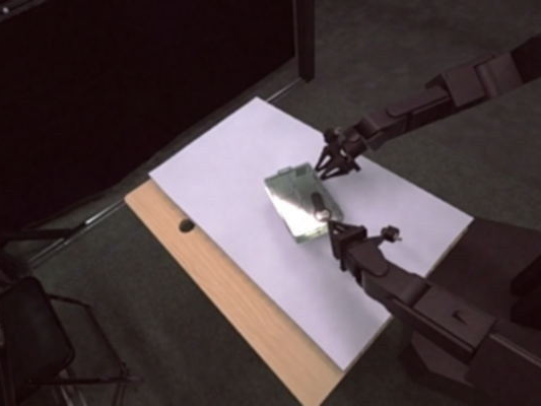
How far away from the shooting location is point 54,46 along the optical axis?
4.308ft

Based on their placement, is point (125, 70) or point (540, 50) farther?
point (125, 70)

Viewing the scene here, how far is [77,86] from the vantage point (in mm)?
1439

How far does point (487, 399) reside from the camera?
1.009 metres

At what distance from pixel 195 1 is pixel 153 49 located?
309 mm

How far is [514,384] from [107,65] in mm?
1756

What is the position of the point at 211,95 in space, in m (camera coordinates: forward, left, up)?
(2.038, 0.361, 0.652)

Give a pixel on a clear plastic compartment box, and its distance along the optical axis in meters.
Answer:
[310, 197], 0.834 meters

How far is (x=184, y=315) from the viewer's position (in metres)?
1.429

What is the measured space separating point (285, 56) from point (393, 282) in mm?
2060

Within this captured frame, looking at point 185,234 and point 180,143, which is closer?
point 185,234

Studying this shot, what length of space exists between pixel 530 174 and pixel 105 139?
209.0cm

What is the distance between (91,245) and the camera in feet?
5.539

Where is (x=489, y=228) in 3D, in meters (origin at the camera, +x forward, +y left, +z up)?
(1.264, -0.798, -0.095)

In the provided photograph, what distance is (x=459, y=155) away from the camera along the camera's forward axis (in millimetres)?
1798

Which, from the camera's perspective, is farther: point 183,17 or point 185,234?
point 183,17

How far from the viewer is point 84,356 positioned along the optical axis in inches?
53.64

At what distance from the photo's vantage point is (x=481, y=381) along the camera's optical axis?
1.563 feet
